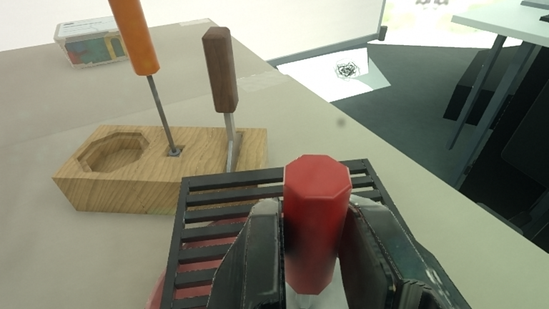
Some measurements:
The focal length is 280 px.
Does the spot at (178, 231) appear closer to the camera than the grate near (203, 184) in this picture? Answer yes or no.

yes

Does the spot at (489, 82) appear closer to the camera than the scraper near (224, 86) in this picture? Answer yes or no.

no

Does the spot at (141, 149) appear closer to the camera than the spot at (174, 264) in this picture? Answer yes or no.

no

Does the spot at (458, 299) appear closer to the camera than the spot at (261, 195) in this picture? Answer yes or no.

yes

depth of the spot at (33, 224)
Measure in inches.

9.4 inches

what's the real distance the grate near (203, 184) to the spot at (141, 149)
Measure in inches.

5.1 inches

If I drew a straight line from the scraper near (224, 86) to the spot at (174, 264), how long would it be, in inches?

4.4 inches

